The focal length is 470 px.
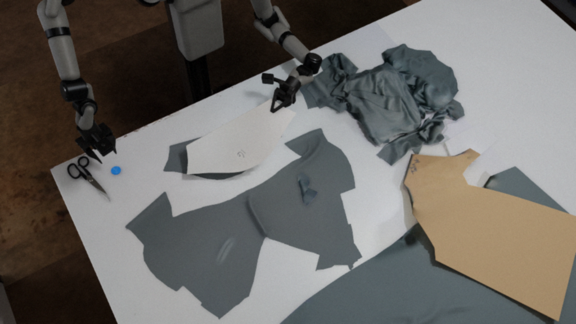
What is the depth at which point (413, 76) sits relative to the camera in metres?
1.847

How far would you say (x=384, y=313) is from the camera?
4.620 feet

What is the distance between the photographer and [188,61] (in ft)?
6.562

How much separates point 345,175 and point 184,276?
25.12 inches

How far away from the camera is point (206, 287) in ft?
4.756

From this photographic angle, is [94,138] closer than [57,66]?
No

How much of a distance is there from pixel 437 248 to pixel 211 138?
82.1 cm

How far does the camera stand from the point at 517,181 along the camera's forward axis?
5.482 feet

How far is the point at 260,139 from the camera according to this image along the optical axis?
1613 mm

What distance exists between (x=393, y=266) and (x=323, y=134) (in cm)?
53.5

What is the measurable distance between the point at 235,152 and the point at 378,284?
629mm

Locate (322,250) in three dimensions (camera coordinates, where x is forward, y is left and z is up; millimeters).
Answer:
(1526, -112, -284)

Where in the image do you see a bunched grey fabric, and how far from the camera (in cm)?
(421,72), 185.8 cm

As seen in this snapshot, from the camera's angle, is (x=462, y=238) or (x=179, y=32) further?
(x=179, y=32)

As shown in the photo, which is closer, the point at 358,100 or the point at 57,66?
the point at 57,66

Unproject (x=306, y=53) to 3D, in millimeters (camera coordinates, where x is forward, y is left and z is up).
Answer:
(1743, -67, 401)

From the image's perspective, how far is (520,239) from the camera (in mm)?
1488

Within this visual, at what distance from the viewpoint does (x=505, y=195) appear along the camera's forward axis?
1.565m
